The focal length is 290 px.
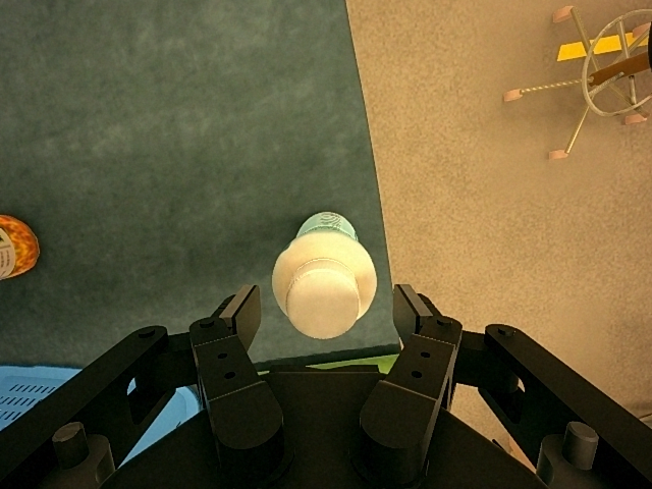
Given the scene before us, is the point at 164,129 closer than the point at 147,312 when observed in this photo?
Yes

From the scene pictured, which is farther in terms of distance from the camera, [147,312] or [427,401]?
[147,312]

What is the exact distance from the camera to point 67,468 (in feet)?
0.199

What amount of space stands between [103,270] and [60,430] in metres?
0.330

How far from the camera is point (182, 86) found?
284 millimetres

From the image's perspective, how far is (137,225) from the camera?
31.5cm

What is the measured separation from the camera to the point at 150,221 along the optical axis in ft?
1.031

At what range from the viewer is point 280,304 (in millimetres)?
179

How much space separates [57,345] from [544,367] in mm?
477

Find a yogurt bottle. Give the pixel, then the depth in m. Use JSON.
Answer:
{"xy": [324, 230], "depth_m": 0.178}

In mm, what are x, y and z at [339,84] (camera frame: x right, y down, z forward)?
(13, -155, 281)

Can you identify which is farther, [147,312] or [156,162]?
[147,312]

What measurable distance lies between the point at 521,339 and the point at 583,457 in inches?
1.47

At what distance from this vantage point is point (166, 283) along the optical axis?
1.082 feet

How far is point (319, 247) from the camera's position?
0.167 metres

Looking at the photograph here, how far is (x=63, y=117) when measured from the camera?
292 mm

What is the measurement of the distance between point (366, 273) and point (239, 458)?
129 millimetres

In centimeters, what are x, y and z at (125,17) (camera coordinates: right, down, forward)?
(-18.7, -21.1, 27.1)
